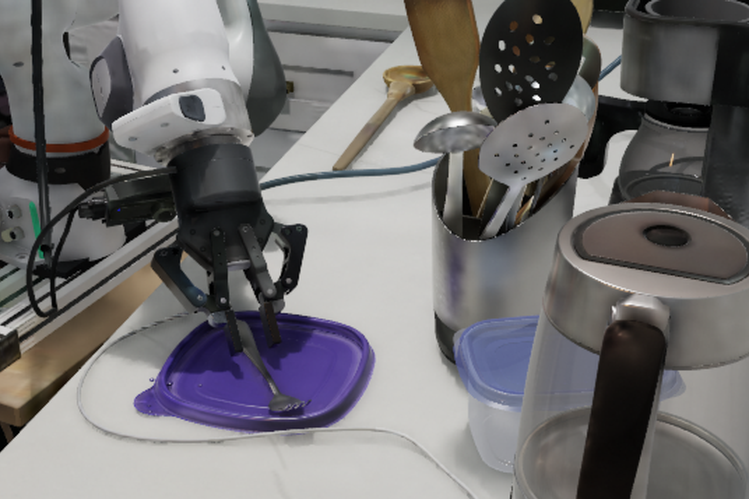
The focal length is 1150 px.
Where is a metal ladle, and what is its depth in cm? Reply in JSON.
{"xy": [447, 136], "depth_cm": 85.0}
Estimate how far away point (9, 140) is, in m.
1.435
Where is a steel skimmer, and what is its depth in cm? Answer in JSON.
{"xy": [528, 169], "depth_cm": 81.5}
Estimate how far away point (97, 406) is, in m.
0.919
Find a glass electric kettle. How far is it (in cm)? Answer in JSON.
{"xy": [629, 406], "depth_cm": 58.0}
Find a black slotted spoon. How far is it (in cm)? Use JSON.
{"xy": [565, 51], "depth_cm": 74.6}
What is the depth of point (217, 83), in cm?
97.2
